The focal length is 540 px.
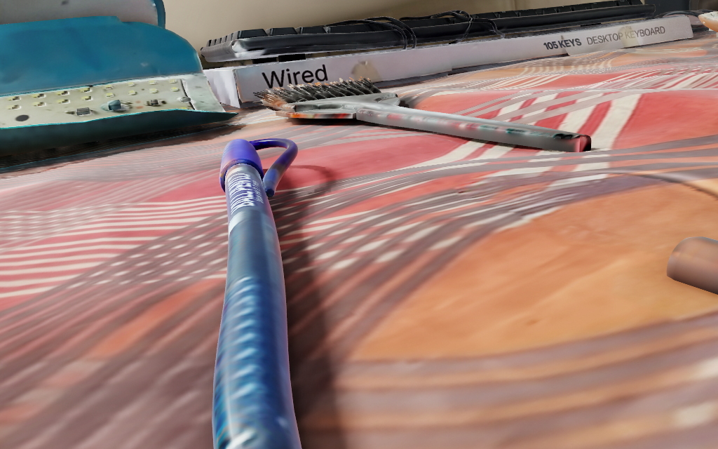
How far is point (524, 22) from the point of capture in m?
0.489

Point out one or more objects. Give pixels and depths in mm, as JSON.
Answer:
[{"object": "blue white panel", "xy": [80, 71], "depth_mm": 319}, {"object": "blue pen", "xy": [257, 294], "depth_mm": 62}, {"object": "black keyboard", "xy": [573, 15], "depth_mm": 513}, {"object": "black bristle brush", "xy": [323, 101], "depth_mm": 265}]

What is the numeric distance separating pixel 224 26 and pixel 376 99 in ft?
1.168

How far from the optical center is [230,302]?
6.2 centimetres

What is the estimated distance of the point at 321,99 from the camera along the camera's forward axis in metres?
0.270

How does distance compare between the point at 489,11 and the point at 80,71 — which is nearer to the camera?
the point at 80,71

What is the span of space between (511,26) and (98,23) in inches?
13.27

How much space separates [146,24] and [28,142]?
0.442 feet

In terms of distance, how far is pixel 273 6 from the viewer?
57.5 centimetres

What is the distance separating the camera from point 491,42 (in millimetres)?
445

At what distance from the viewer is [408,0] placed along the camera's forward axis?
635 millimetres

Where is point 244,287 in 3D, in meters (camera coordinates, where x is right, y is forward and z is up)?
(-0.013, 0.064, -0.007)

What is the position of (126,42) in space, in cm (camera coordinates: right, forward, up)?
(-14.4, 33.5, 11.3)

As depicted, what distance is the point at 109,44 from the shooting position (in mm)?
331

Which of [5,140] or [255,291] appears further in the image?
[5,140]

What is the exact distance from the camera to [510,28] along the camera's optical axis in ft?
1.593

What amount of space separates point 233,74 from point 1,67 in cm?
13.1

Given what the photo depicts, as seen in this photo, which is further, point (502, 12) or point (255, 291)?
point (502, 12)
